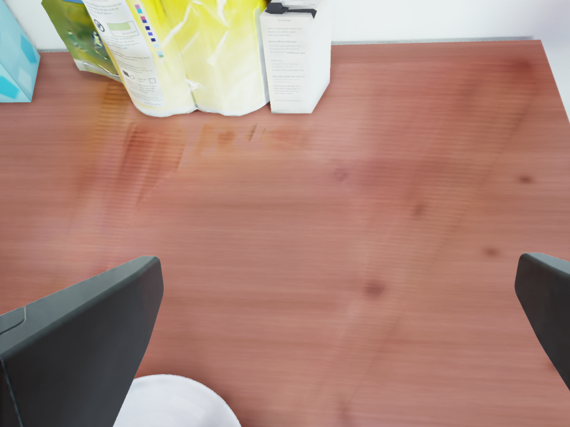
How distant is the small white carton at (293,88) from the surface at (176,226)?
Best guess: 23.1 cm.
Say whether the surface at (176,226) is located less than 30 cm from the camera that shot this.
No
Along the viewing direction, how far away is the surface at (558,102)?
I'd say 58.0 cm.
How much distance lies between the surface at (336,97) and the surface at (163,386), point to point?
roughly 42.9 cm
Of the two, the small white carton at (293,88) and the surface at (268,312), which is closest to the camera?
Looks like the surface at (268,312).
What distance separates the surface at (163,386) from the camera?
40.8 cm.
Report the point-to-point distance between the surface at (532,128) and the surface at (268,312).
I'd say 40.6 cm.
